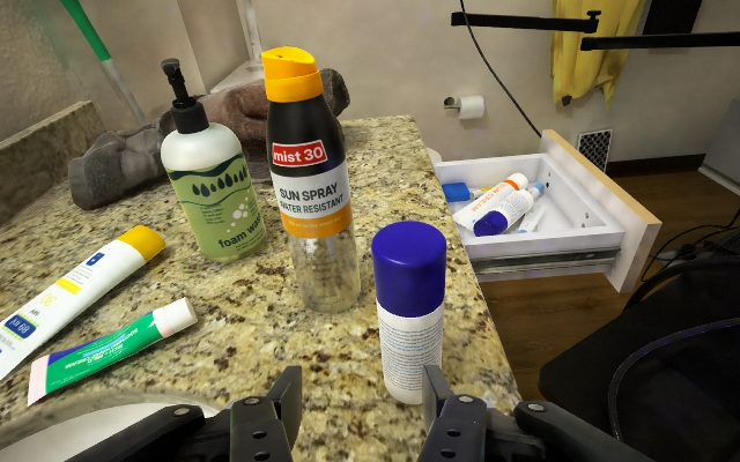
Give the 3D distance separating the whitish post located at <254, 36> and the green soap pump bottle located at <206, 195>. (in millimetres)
1223
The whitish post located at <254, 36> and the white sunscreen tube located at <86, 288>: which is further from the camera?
whitish post
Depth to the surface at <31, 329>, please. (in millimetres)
307
